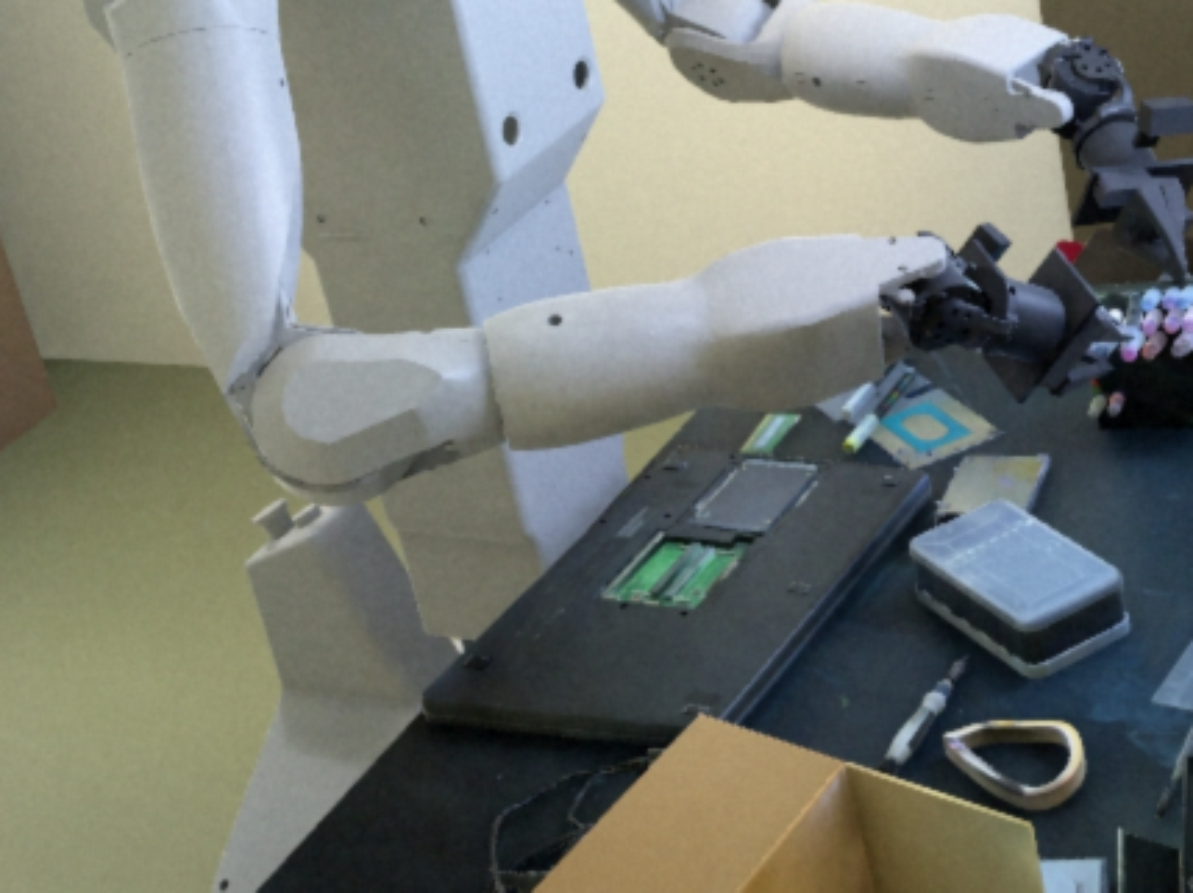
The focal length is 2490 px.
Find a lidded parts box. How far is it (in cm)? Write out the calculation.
Position in the image: (1041, 632)
Edge pixels: (978, 644), (1059, 532)
Apparent span = sqrt((1059 - 978)^2 + (644 - 532)^2) = 138 px
Real span ≈ 10.8 cm
Distance from the camera = focal length * real span / apparent span = 2490 * 10.8 / 138 = 194.9 cm
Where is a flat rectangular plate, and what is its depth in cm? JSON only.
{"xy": [944, 432], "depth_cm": 215.0}
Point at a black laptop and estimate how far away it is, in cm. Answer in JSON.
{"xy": [654, 627], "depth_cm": 190.7}
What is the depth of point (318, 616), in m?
2.411
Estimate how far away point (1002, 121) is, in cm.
219.2
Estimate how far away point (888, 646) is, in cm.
186.5
